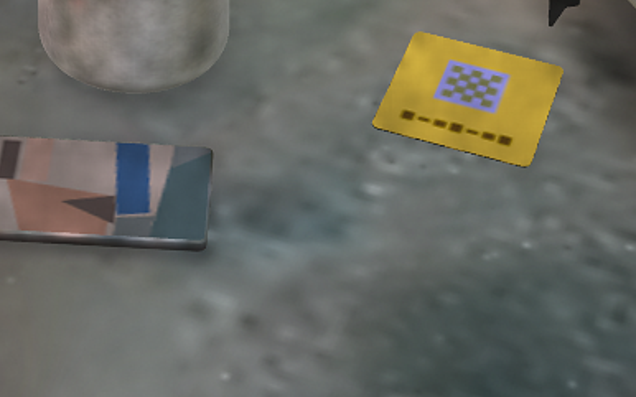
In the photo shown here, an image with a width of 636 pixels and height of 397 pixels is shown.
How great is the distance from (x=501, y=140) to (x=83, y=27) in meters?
0.205

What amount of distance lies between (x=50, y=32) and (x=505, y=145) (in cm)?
22.4

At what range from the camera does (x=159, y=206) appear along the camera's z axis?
2.432ft

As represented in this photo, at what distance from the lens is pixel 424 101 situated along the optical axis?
818 millimetres

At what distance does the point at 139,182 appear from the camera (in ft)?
2.467

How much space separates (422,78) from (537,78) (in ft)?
0.190

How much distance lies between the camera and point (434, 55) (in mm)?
846

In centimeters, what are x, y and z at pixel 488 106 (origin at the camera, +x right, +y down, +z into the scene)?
(8.3, -4.5, 81.9)

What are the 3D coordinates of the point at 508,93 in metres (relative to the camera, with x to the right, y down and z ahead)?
(0.093, -0.052, 0.828)

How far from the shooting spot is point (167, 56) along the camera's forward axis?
31.17 inches

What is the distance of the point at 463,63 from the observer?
33.16 inches

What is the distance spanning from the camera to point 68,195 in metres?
0.742

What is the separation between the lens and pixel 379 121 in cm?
80.5
